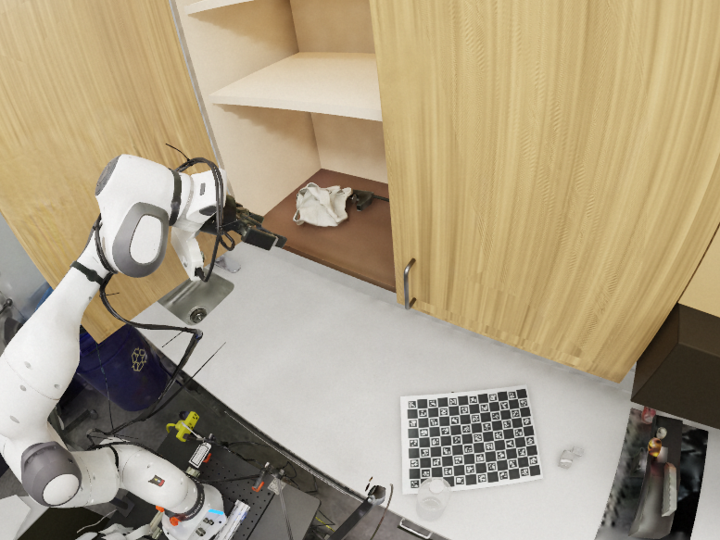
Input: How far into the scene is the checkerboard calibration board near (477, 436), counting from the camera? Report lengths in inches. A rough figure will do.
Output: about 40 inches
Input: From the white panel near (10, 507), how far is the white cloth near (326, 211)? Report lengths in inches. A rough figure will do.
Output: about 69 inches
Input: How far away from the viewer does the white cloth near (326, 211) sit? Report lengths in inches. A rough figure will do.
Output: about 36 inches
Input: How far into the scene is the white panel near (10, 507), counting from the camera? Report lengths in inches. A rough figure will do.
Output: about 37 inches
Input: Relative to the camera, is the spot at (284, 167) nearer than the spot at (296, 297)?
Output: yep
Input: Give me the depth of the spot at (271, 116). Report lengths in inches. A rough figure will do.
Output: about 35 inches
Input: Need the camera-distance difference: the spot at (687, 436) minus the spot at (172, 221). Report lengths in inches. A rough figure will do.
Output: about 12 inches
